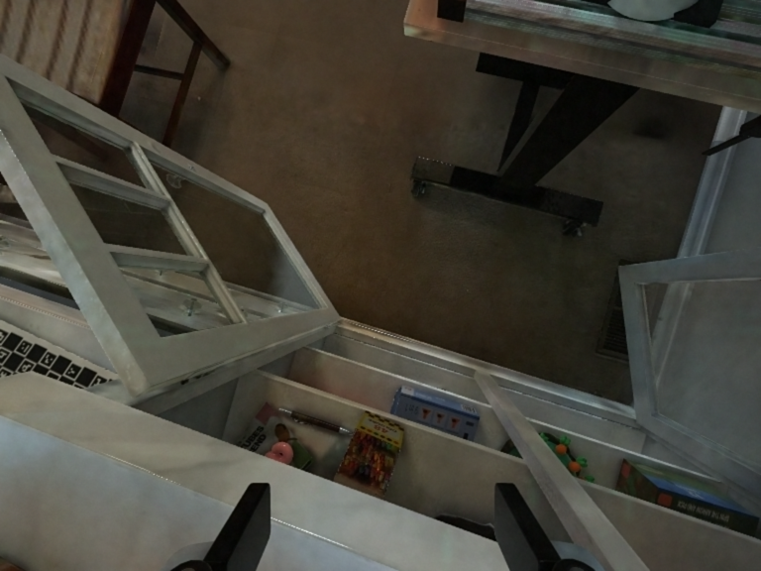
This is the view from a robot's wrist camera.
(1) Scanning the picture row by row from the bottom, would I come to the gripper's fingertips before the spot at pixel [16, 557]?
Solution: No.
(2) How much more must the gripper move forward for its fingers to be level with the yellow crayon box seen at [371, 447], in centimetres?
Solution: Around 37.3 centimetres forward.
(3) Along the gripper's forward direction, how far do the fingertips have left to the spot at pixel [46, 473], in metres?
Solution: Still 0.101 metres.
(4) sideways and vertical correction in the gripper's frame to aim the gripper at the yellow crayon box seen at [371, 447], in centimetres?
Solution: Aligning the claw with the yellow crayon box seen at [371, 447] in the gripper frame takes 1.5 centimetres left and 17.9 centimetres down.
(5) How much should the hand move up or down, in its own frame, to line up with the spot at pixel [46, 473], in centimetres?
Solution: The up/down offset of the spot at pixel [46, 473] from the tool axis, in the gripper frame, is 5.5 centimetres down.
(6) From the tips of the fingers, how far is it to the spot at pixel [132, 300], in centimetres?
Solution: Something like 39.7 centimetres.
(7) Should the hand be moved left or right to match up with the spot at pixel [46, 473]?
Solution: I'd say left.
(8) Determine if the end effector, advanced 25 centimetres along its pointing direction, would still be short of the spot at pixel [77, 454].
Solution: No.
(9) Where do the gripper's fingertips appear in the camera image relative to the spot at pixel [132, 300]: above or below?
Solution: In the camera image, the gripper's fingertips are below the spot at pixel [132, 300].
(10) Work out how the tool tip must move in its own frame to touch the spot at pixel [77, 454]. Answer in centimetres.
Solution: The hand-frame displacement from the fingertips to the spot at pixel [77, 454] is 21.4 centimetres left, 4.1 centimetres down and 9.9 centimetres forward.
